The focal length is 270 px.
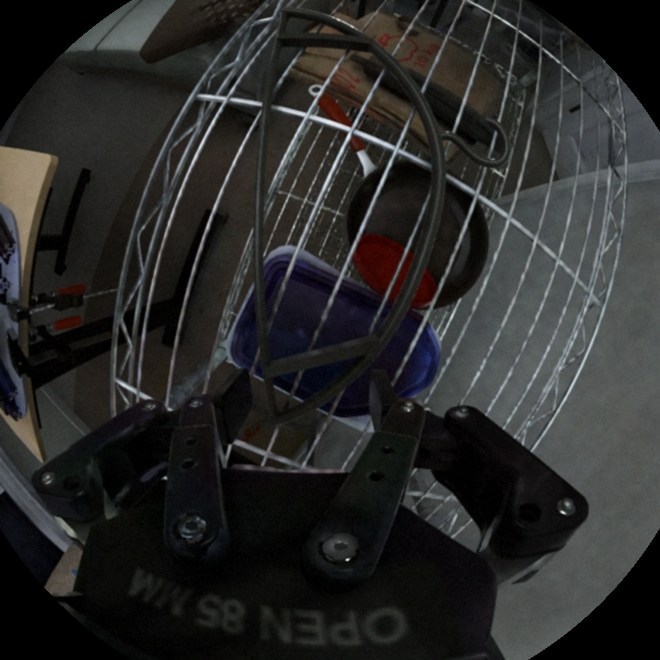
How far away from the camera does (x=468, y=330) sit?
0.661 meters

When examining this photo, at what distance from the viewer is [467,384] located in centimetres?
55.1

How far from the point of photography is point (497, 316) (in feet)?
1.883

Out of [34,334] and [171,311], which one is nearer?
[34,334]

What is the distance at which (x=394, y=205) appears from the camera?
415 mm

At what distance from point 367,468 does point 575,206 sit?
795mm

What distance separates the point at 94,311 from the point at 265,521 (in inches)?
69.57

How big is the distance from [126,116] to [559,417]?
2.151 meters

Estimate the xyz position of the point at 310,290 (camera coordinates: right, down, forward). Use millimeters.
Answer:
(-24, -49, 332)

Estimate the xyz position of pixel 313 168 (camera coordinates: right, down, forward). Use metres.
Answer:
(-0.073, -0.701, 1.007)

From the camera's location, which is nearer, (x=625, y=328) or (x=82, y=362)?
(x=625, y=328)

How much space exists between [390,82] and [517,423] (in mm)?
640

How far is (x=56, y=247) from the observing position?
894 mm

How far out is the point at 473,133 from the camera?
33.7 centimetres

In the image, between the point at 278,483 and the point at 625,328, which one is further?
the point at 625,328

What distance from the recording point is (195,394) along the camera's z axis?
125.9 centimetres

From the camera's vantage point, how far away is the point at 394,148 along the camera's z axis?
0.438 ft
